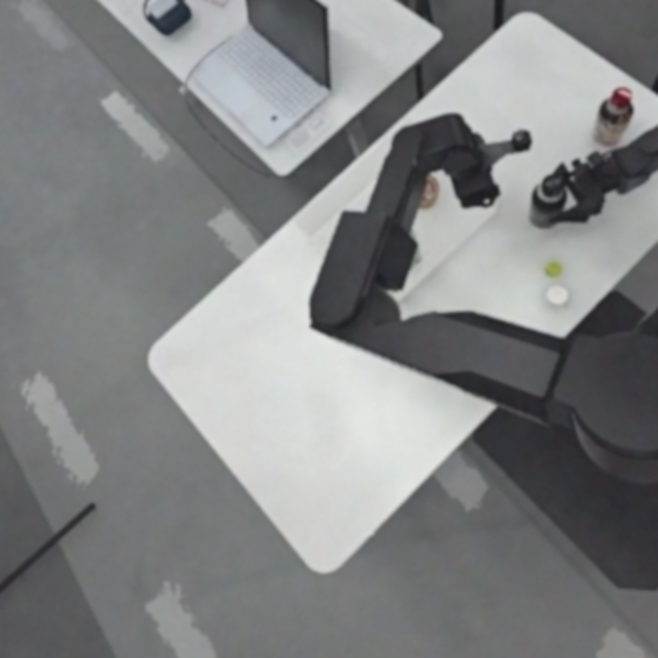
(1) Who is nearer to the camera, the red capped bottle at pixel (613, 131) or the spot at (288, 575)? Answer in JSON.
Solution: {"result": "red capped bottle at pixel (613, 131)"}
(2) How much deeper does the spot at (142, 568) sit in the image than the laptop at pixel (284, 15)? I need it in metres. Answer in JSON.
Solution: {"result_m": 0.54}
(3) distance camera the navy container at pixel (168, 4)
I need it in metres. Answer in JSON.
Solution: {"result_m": 1.54}
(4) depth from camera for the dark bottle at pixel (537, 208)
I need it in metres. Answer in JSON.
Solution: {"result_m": 0.92}
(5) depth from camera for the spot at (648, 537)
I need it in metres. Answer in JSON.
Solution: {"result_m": 1.28}
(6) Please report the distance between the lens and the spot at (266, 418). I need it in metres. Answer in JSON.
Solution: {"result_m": 1.07}
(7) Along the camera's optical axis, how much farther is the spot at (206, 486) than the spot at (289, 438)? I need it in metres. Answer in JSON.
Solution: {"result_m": 0.83}
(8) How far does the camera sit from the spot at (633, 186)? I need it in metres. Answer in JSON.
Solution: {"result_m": 0.91}
